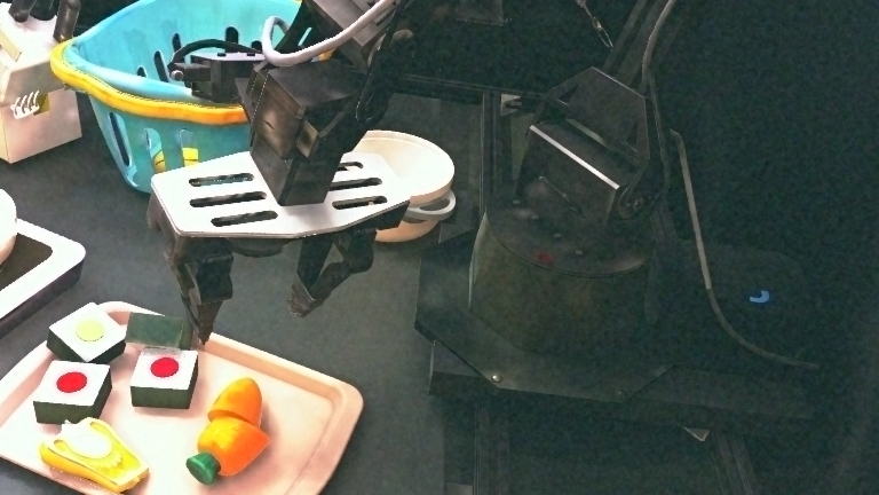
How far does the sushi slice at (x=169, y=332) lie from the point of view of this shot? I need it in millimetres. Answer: 566
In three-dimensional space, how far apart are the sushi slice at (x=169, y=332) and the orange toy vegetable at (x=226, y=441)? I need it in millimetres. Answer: 103
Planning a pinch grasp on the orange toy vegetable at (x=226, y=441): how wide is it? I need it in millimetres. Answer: 44
